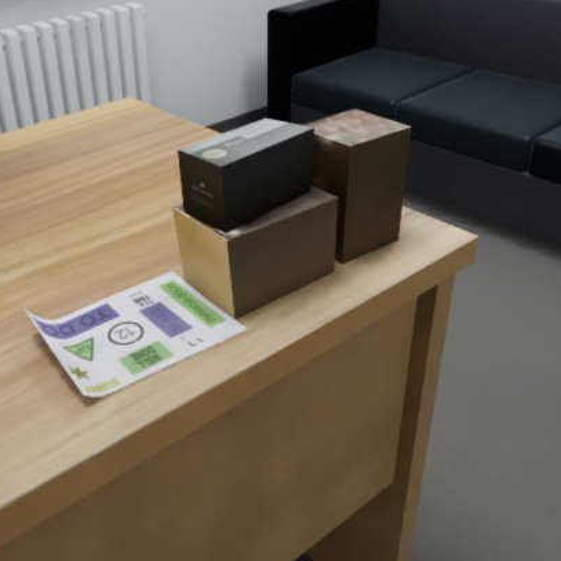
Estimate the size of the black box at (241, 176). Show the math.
Real span ≈ 14.6 cm
Edge pixels: (182, 198), (312, 151)
Span in the image = √((312 - 182)² + (198 - 151)²) = 138 px
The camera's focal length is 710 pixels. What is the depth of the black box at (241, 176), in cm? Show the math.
Depth = focal length × real span / span in the image = 710 × 14.6 / 138 = 75.1 cm
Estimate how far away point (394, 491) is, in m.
1.08
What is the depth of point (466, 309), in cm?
200.6
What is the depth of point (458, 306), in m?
2.02
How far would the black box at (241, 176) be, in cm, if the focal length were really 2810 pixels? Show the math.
Depth = focal length × real span / span in the image = 2810 × 14.6 / 138 = 297.3 cm
